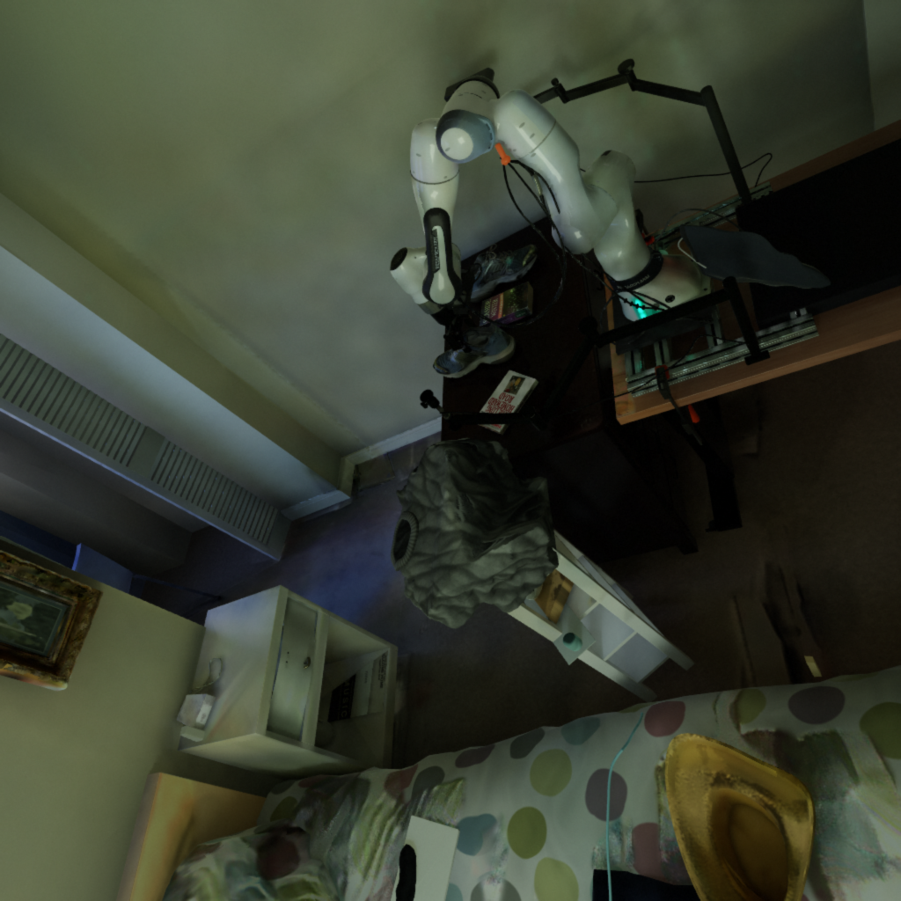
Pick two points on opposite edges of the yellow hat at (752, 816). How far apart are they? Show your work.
Actual size ≈ 26.3 cm
Opposite edges: (670, 816), (815, 816)
Size in the image = 815 - 670 = 145 px
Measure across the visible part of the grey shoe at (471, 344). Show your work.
Actual size ≈ 10.9 cm
Opposite edges: (466, 329), (478, 364)
Size in the image = √((478 - 466)² + (364 - 329)²) = 37 px
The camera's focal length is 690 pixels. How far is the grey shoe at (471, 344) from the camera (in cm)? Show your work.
Distance from the camera = focal length × actual size / size in the image = 690 × 10.9 / 37 = 203.3 cm
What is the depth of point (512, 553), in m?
1.328
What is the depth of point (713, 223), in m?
1.800
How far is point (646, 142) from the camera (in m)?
2.103
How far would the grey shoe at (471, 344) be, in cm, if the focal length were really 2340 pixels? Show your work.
Distance from the camera = focal length × actual size / size in the image = 2340 × 10.9 / 37 = 689.4 cm
